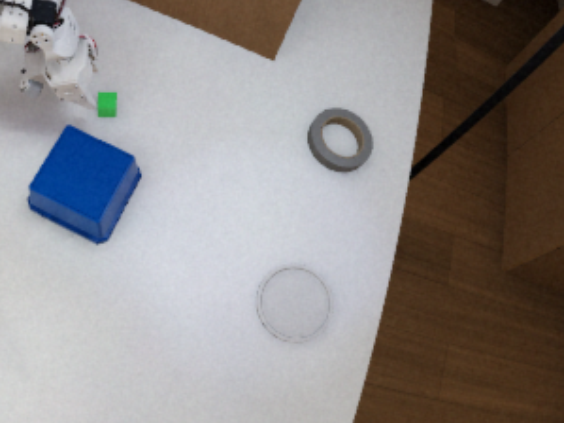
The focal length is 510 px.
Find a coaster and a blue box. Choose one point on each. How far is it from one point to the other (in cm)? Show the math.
Coaster: pixel (310, 308), depth ~ 60.6 cm
Blue box: pixel (82, 178), depth ~ 56.9 cm
Gap in the image plane ~ 31.4 cm
Depth gap = 60.6 - 56.9 = 3.7 cm
Straight-line distance = sqrt(gap in the image plane**2 + depth gap**2) = sqrt(31.4**2 + 3.7**2) = 31.6 cm
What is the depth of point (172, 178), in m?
0.653
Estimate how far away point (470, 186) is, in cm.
166.5
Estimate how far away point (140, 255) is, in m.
0.597
